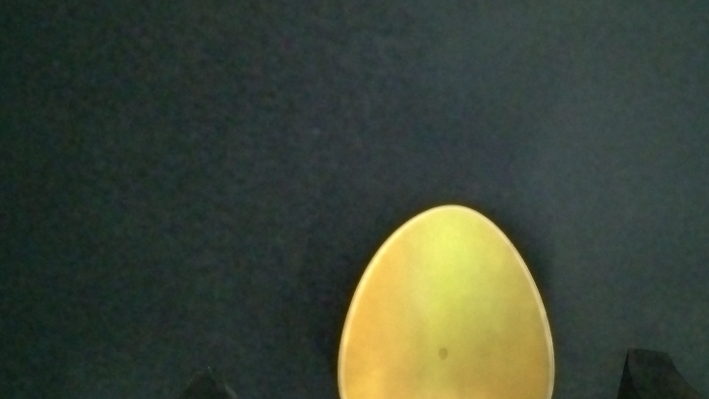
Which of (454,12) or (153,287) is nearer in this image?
(454,12)

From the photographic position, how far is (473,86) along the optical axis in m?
0.086

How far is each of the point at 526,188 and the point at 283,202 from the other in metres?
0.041

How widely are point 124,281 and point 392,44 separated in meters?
0.064

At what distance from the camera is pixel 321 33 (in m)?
0.085

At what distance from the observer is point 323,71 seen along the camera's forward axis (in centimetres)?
8.7

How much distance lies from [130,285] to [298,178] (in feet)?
0.126

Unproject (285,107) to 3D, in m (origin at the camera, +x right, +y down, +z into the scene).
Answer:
(-0.011, -0.015, 0.090)

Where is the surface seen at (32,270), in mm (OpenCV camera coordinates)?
(-58, 13, 105)

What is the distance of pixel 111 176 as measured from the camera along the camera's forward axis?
0.097m

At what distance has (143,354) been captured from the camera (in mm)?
111

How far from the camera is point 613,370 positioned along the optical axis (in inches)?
4.06

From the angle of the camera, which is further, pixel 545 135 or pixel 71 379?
pixel 71 379

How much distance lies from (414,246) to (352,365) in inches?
0.85

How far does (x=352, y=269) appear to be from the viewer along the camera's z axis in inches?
3.93

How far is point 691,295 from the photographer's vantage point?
96 millimetres

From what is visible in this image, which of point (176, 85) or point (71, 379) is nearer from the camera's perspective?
point (176, 85)
